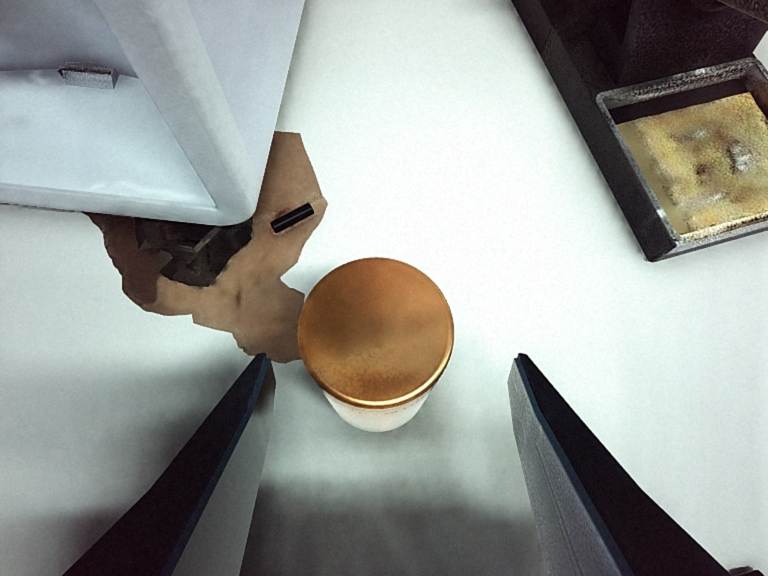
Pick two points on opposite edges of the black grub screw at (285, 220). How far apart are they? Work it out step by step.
Real size ≈ 1.6 cm
Edge pixels: (272, 228), (311, 207)
Size in pixels = √((311 - 272)² + (228 - 207)²) = 44 px
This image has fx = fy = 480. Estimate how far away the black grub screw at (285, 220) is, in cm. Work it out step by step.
Distance from the camera = focal length · real size / size in pixels = 480 · 1.6 / 44 = 17.5 cm
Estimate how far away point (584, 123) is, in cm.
19.3
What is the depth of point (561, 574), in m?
0.096
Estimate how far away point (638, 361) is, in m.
0.165
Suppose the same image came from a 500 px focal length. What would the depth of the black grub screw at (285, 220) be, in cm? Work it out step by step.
Distance from the camera = focal length · real size / size in pixels = 500 · 1.6 / 44 = 18.2 cm
